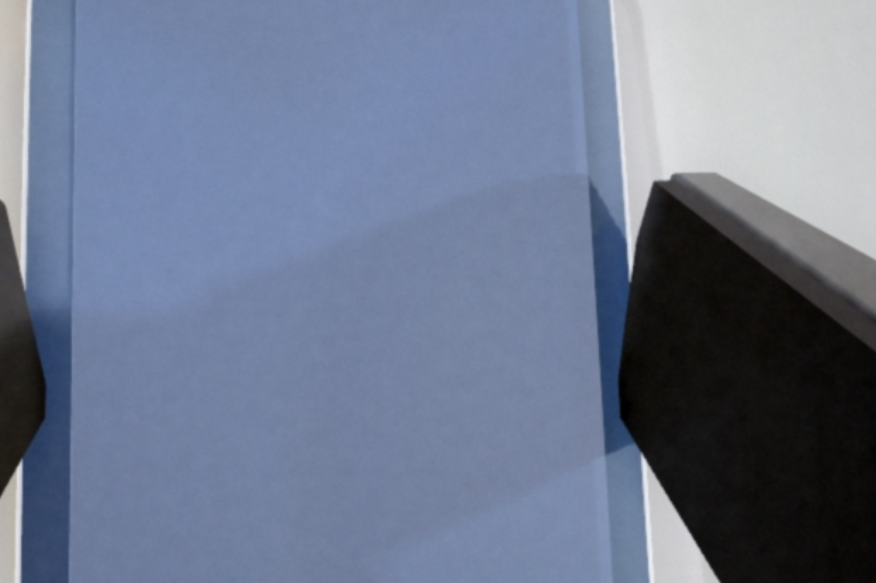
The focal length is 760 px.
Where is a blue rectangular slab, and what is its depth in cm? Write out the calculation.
Pixel: (276, 493)
Endpoints: (71, 325), (597, 325)
Span in pixels = 597 − 71 = 526 px
True span ≈ 5.3 cm
Depth = focal length × true span ÷ span in pixels = 760 × 5.3 ÷ 526 = 7.7 cm
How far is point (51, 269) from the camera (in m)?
0.078
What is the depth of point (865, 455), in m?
0.041
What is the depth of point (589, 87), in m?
0.080
